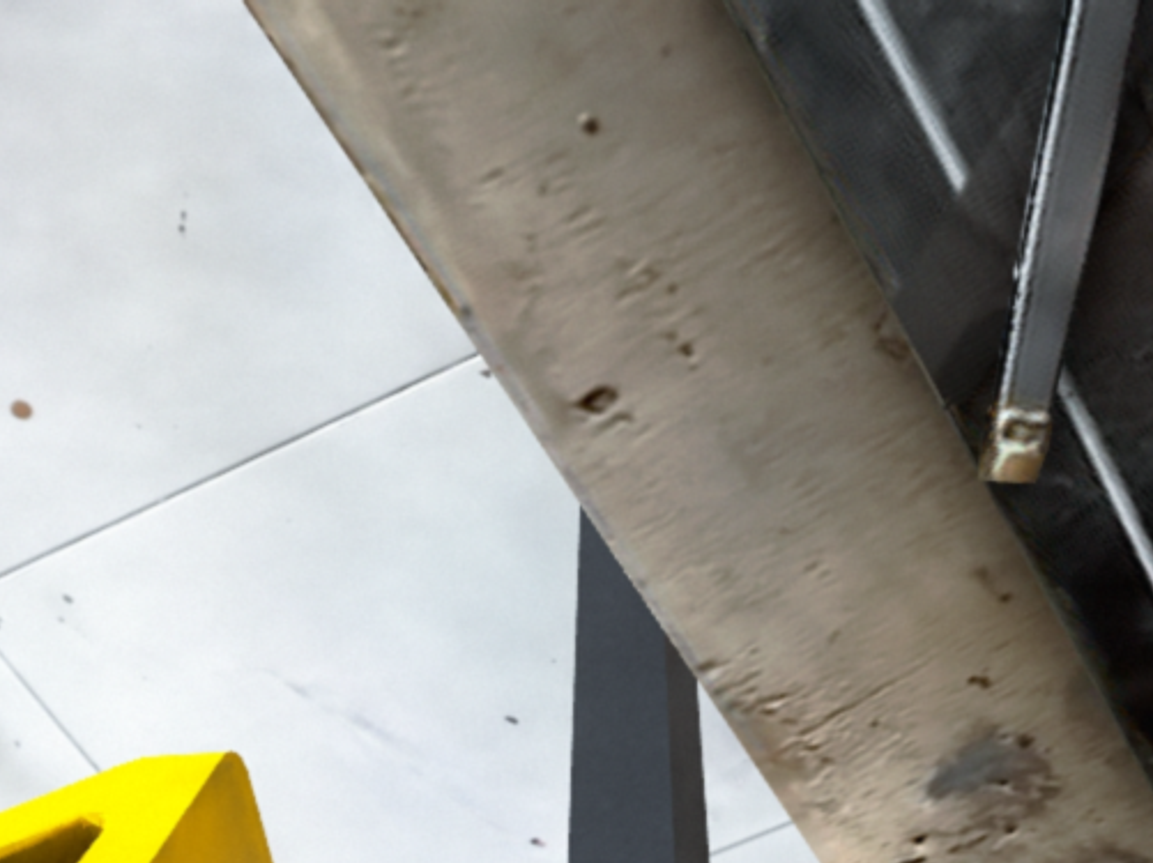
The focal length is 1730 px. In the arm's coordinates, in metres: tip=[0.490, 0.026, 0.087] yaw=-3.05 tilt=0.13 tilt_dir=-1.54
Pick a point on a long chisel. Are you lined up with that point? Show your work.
Long chisel: pixel (1041, 277)
Going straight down, the gripper lands at: (660, 50)
Offset right in the picture ≈ 0.049 m
Offset up in the picture ≈ -0.028 m
Picture right, in the arm's axes = (cos(yaw), sin(yaw)) = (cos(-3.05), sin(-3.05)) = (-0.996, -0.091)
Picture up, in the arm's axes = (-sin(yaw), cos(yaw)) = (0.091, -0.996)
Move = offset right · picture right + offset up · picture up = 0.049 · (-0.996, -0.091) + (-0.028) · (0.091, -0.996) = (-0.051, 0.023) m
New position = tip + move = (0.490, 0.026) + (-0.051, 0.023) = (0.439, 0.049) m
Length of the move = √((-0.051)² + 0.023²) = 0.056 m
Lined up (within 0.02 m)? 0.056 ≥ 0.02, so no
